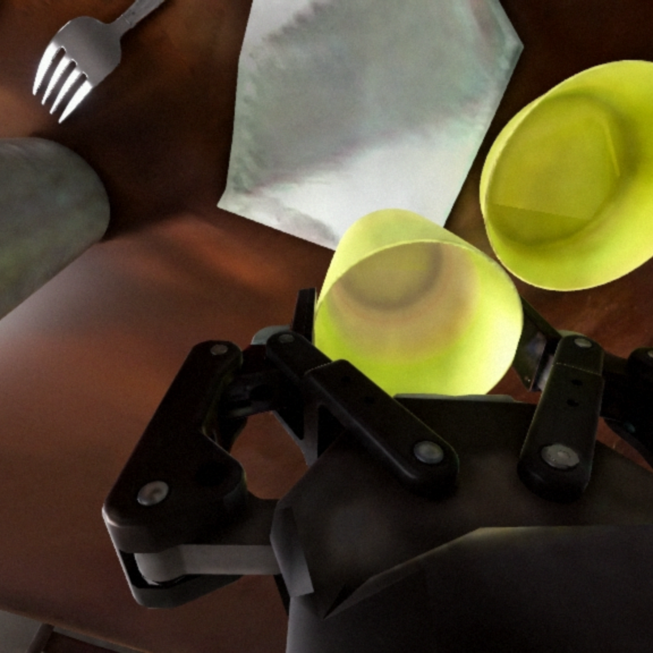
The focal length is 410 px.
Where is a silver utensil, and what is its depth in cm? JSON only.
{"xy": [94, 44], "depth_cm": 21.6}
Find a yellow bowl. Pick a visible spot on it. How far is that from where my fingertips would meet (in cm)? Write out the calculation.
Where the fingertips would meet: pixel (403, 302), depth ≈ 17.5 cm
Yellow bowl: pixel (562, 210), depth ≈ 27.6 cm
Forward = object depth - fingertip depth = 27.6 - 17.5 = 10.1 cm
Right of the fingertips ≈ 12.3 cm
Down from the fingertips ≈ -6.8 cm
Straight-line distance = √(forward² + right² + down²) = √(10.1² + 12.3² + (-6.8)²) = 17.3 cm
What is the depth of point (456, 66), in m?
0.23
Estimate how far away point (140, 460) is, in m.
0.08
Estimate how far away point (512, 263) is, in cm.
25.6
